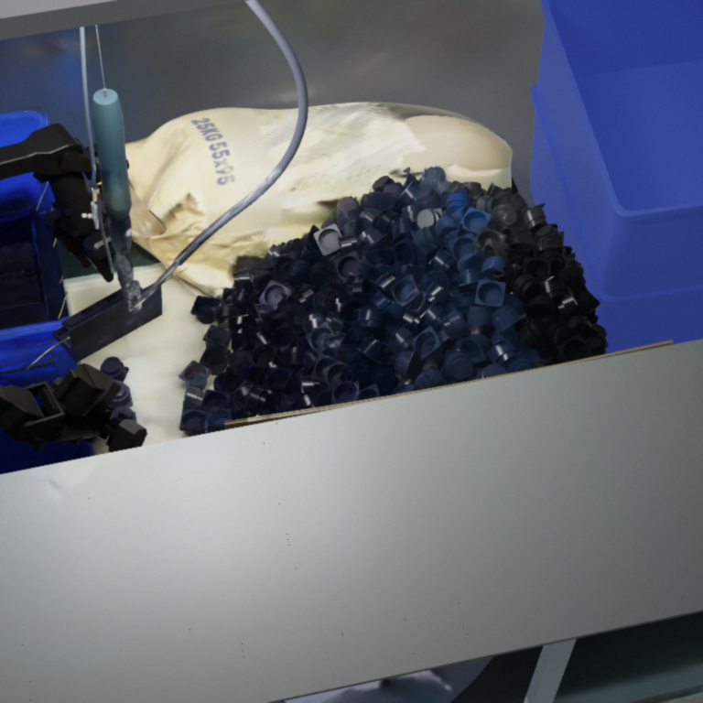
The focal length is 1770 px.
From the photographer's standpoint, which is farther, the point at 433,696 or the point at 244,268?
the point at 244,268

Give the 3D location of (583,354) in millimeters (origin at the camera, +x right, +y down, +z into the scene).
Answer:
(358, 5, 2728)

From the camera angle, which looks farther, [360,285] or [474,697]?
[360,285]

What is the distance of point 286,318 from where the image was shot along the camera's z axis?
9.614 feet

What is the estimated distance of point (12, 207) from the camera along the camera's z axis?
139.52 inches

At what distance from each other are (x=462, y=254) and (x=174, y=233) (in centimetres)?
52.1

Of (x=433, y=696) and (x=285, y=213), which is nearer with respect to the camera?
(x=433, y=696)

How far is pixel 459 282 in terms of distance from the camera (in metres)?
2.780

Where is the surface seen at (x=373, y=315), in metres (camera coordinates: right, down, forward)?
(0.035, -0.057, 2.799)

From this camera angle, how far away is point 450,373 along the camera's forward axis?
2725 millimetres

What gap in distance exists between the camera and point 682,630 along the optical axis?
106.23 inches

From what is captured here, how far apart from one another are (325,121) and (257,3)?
0.730 m

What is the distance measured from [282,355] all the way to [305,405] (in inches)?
7.62

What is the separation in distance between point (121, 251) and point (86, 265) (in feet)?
1.146

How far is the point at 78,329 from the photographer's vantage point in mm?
2944

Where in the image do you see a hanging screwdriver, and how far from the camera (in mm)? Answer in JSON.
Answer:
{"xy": [104, 126], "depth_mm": 2478}

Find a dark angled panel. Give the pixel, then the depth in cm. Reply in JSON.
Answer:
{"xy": [107, 325], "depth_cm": 298.8}

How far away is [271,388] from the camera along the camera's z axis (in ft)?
9.265

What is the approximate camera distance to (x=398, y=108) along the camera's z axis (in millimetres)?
3164
